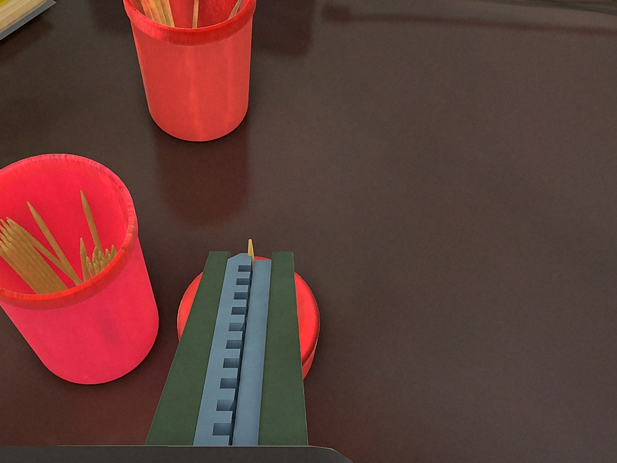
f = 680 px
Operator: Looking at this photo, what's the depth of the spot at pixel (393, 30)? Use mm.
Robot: 350 millimeters
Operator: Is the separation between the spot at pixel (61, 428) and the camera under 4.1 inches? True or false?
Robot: False
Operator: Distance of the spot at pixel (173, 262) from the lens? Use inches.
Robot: 10.7 inches
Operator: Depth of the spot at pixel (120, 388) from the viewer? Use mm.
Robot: 245 millimeters
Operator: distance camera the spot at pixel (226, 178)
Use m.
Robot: 0.295 meters
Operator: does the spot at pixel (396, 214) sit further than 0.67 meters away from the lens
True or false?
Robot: False
